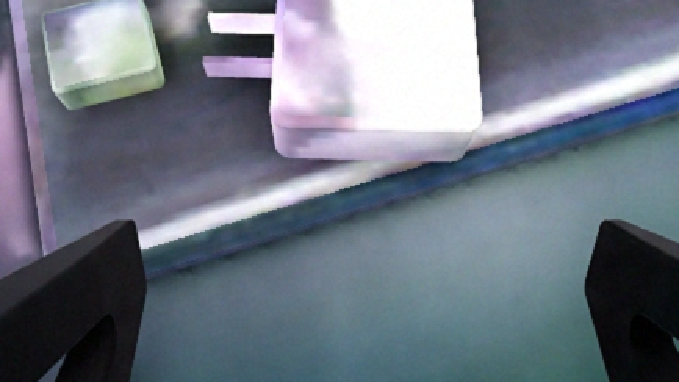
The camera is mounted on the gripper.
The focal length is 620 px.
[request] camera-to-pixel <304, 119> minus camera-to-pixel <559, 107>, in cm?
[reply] -2.3 centimeters
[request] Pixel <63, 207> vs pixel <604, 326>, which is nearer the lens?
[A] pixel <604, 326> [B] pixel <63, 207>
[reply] A
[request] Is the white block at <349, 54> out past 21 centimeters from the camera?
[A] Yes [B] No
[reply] B
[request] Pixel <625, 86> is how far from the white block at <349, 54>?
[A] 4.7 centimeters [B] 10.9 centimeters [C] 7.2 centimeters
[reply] C
